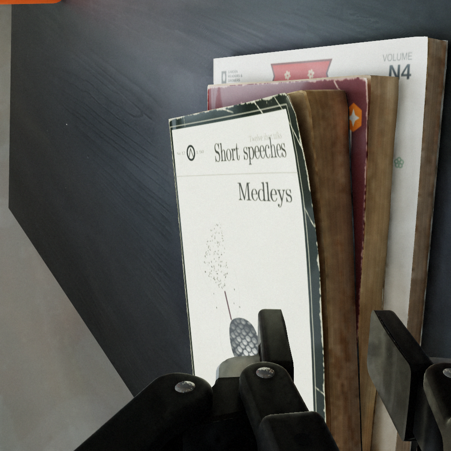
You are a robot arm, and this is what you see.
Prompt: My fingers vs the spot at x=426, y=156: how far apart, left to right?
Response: right: 1.8 in

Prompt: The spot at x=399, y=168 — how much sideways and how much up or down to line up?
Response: right: 1.5 in and up: 1.9 in

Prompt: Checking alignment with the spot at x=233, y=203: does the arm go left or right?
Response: left

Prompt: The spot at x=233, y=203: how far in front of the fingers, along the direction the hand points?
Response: 3.2 in

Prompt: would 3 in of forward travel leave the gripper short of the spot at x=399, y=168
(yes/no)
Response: no

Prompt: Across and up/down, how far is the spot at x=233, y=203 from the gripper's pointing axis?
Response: left: 1.1 in and up: 1.0 in

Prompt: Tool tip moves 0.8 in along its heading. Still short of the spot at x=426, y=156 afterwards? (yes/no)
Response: yes

